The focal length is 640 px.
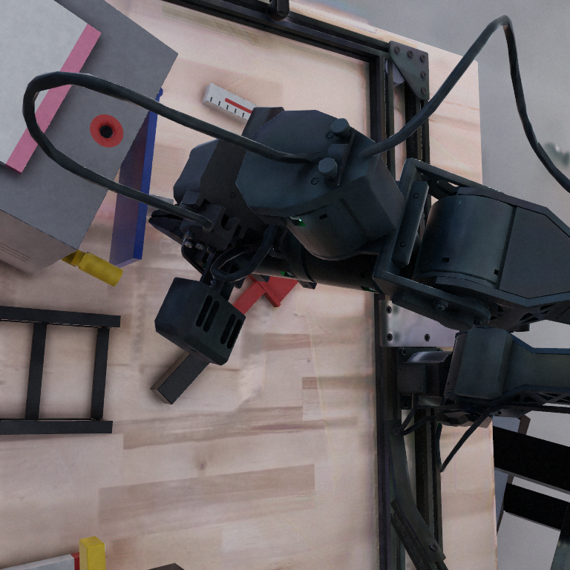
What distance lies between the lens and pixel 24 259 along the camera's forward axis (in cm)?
48.2

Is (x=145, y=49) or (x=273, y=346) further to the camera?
(x=273, y=346)

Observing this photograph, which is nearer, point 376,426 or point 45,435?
point 45,435

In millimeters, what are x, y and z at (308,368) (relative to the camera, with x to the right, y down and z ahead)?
(24, 86, 663)

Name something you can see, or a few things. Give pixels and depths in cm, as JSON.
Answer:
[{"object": "black rack", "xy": [35, 315], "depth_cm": 50.0}]

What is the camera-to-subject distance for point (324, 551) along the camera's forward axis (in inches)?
25.68

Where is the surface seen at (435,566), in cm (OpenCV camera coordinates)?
(14.7, 27.5, 62.7)

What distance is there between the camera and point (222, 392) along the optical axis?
610 millimetres

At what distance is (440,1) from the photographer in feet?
6.764

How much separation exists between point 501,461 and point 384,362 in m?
0.475

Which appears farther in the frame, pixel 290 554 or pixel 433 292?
pixel 290 554

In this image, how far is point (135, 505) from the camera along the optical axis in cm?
55.7

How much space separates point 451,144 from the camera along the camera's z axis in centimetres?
80.7

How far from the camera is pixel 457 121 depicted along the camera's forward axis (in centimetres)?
81.7

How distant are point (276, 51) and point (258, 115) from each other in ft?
0.802

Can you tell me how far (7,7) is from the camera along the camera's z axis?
1.280 feet

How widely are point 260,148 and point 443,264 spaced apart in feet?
0.402

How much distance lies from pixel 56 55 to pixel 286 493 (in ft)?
1.460
